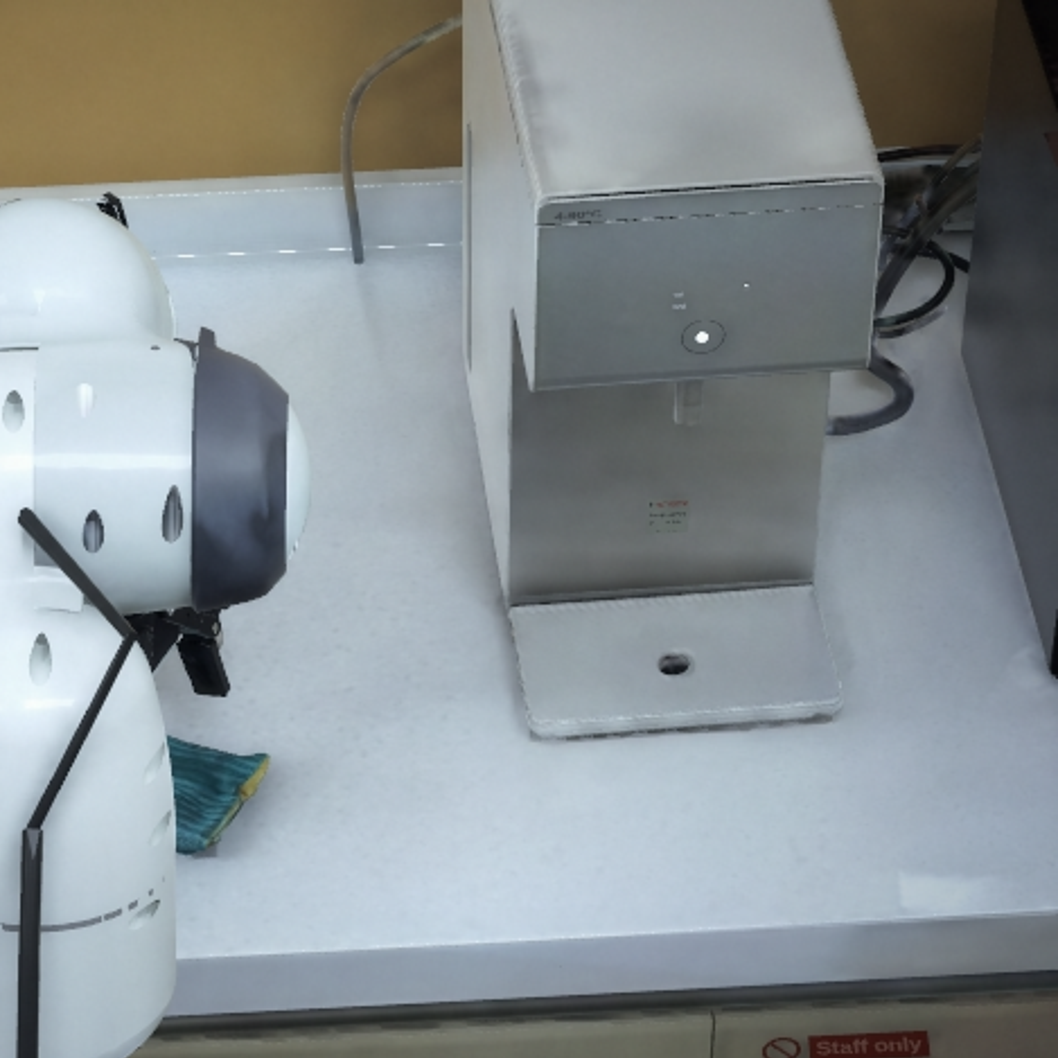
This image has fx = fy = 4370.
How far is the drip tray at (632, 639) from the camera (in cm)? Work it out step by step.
Actual span ~ 18.0 cm
Edge pixels: (519, 671), (831, 647)
Span in the image = sqrt((831 - 519)**2 + (671 - 647)**2) = 313 px
Distance from the camera = focal length * actual span / span in the image = 4370 * 18.0 / 313 = 251.3 cm
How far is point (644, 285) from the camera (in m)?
2.259
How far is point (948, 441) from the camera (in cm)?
266.4
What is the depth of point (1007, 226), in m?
2.546
